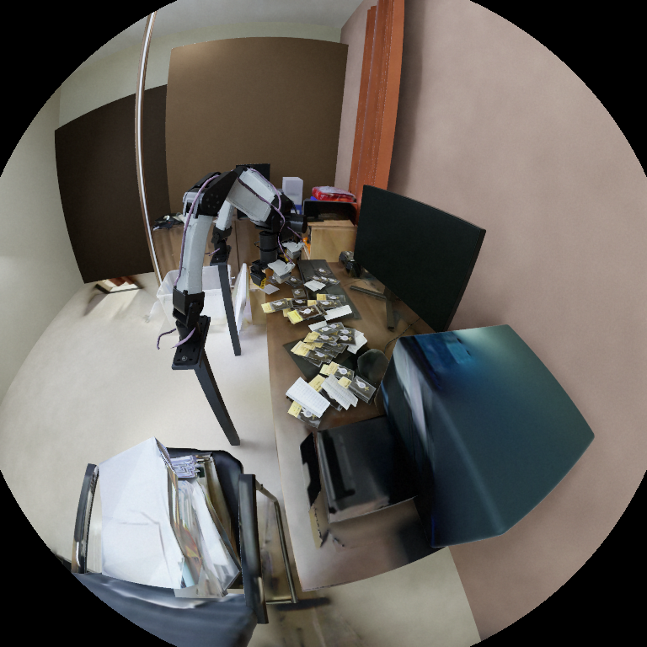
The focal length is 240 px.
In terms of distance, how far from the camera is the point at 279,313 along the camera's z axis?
76.5 cm

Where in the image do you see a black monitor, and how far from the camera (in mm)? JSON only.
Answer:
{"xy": [409, 247], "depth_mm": 637}

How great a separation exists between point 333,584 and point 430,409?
1.085ft

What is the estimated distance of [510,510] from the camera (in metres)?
0.168

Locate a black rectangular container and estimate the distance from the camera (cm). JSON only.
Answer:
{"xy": [343, 213], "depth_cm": 133.5}

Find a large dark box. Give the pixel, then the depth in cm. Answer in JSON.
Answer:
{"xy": [520, 440], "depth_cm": 24.3}

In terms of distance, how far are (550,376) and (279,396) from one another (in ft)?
1.963

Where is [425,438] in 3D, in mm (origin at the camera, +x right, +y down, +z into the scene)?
(156, 177, 325)

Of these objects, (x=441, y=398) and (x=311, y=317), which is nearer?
(x=441, y=398)

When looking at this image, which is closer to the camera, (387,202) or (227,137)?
(387,202)

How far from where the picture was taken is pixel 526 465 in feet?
0.690

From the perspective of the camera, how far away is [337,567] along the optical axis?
9.92 inches

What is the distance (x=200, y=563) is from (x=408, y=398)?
1.894ft

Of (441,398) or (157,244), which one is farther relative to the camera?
(157,244)

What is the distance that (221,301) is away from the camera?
1.592 meters

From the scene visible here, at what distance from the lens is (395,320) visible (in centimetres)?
78.7

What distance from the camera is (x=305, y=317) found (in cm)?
70.1

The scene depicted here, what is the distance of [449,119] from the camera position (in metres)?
0.578

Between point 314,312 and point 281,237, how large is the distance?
28.5 centimetres

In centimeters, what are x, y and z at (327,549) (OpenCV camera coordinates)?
(0.6, 36.8, 27.8)
